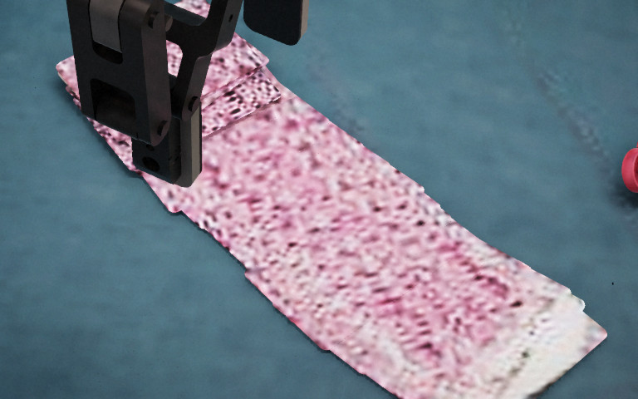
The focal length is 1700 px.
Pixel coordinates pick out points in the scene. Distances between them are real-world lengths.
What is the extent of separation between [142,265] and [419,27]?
20.3 cm

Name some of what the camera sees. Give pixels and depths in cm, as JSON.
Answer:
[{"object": "pink mottled strip", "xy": [542, 354], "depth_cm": 75.1}, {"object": "pink card", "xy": [206, 99], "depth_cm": 82.8}]

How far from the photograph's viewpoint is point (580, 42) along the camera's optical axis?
87.0cm

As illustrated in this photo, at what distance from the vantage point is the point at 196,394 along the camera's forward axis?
0.73 m

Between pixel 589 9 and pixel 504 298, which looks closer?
pixel 504 298

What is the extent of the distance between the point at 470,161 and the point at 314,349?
0.13 m

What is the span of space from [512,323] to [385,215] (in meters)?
0.08

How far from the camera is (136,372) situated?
74.0cm

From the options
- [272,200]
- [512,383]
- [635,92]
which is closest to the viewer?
[512,383]

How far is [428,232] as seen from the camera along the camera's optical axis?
0.79m

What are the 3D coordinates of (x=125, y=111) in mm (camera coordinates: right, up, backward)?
(-57, 26, -501)

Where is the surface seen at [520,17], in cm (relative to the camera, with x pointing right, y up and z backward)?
(10.4, 9.4, -88.0)

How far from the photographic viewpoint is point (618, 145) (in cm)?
82.9

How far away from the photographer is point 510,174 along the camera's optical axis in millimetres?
815

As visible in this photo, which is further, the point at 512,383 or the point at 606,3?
the point at 606,3

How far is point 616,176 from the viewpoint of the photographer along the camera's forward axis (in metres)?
0.82

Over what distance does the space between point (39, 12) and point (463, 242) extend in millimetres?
254

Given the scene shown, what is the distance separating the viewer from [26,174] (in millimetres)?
805
